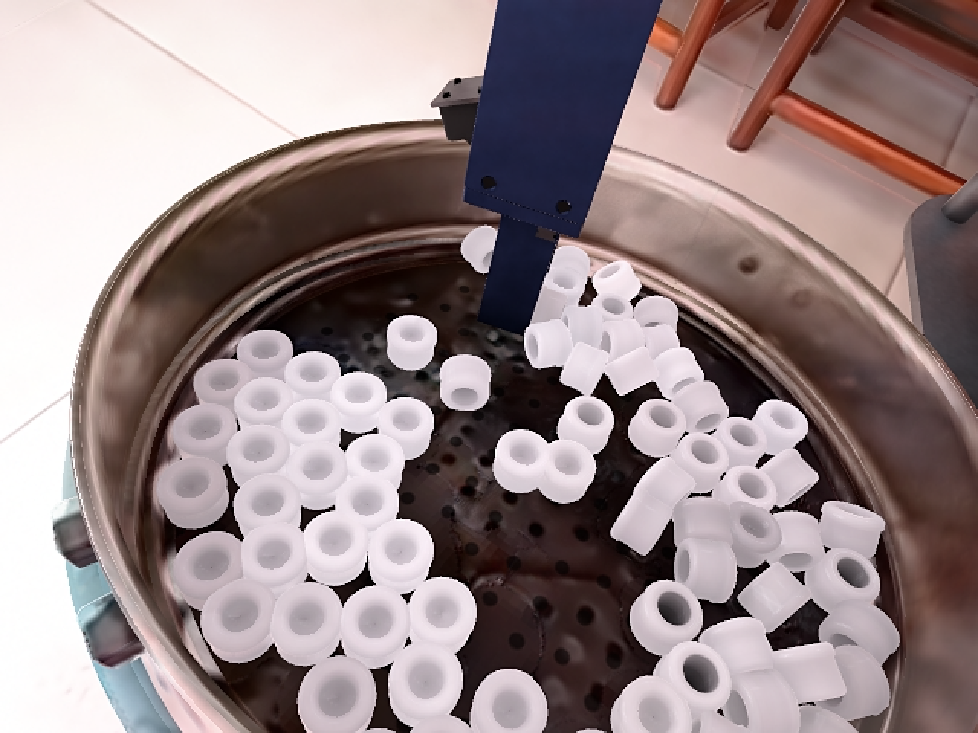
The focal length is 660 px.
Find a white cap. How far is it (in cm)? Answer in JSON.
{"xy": [257, 408], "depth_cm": 27.6}
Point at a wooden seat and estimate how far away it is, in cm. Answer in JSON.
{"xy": [928, 45], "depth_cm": 104.9}
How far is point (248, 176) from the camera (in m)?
0.28
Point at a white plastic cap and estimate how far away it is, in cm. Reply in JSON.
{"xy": [404, 341], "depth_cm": 30.9}
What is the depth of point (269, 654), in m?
0.22
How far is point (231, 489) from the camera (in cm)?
26.3
